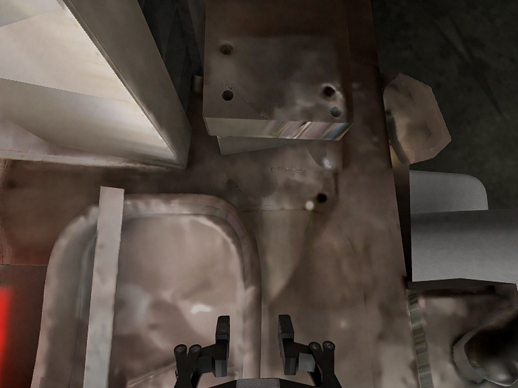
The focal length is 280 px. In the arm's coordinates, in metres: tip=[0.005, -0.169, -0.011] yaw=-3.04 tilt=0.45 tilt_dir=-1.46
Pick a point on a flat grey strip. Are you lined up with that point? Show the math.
Flat grey strip: at (106, 229)
Spot straight below the gripper: (253, 326)
Offset right in the image ≈ -0.107 m
Offset up in the image ≈ 0.068 m
Image right, in the arm's axes = (cos(yaw), sin(yaw)) = (cos(-3.04), sin(-3.04)) = (-0.995, -0.101)
Image up, in the arm's axes = (-sin(yaw), cos(yaw)) = (0.101, -0.995)
Move = offset right · image right + offset up · image up = -0.107 · (-0.995, -0.101) + 0.068 · (0.101, -0.995) = (0.113, -0.057) m
Goal = tip + move = (0.005, -0.169) + (0.113, -0.057) = (0.118, -0.226) m
Length of the move = √(0.113² + (-0.057)²) = 0.127 m
Lined up (within 0.02 m)? 0.127 ≥ 0.02, so no
